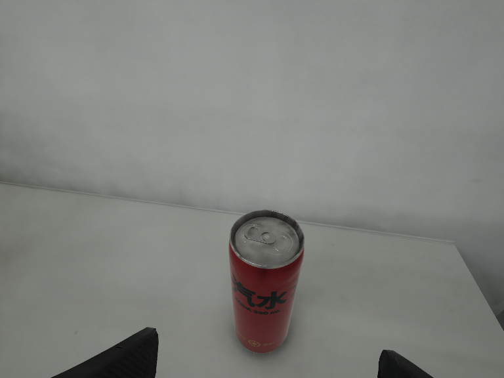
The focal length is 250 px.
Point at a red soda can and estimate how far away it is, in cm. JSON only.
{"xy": [277, 254], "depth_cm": 17.7}
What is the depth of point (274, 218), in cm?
20.6
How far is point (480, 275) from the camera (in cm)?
40.4
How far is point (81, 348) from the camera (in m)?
0.260
